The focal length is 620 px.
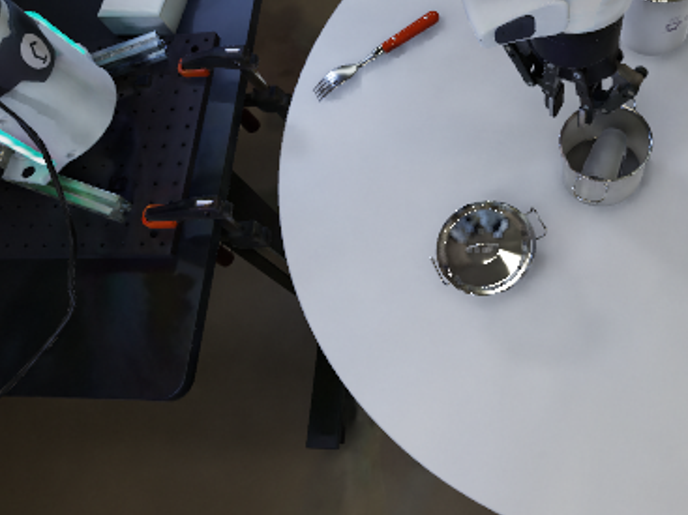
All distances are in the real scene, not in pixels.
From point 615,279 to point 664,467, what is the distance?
0.622 ft

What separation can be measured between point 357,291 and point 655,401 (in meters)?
0.335

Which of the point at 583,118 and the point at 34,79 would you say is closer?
the point at 583,118

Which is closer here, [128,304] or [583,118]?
[583,118]

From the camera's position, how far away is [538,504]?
1.890 ft

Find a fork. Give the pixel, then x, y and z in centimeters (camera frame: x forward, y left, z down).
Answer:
(409,32), at (79.7, -8.7, -29.1)

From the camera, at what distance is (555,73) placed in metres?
0.538

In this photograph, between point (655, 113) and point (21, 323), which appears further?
point (21, 323)

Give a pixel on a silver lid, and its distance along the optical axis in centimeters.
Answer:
[493, 238], 62.6 centimeters

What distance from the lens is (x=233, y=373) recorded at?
1539 millimetres

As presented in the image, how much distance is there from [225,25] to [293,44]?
1.041 m

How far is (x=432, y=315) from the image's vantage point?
0.672 meters

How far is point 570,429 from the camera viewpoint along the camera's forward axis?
588mm

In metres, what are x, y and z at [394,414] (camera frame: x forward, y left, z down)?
(0.649, -0.055, 0.164)

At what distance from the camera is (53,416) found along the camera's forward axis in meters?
1.648

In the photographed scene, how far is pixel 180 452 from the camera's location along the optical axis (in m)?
1.512

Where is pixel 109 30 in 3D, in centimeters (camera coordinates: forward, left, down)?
(90.9, 31.3, -31.1)

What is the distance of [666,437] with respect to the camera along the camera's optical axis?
558 mm

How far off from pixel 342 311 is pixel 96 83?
38.5cm
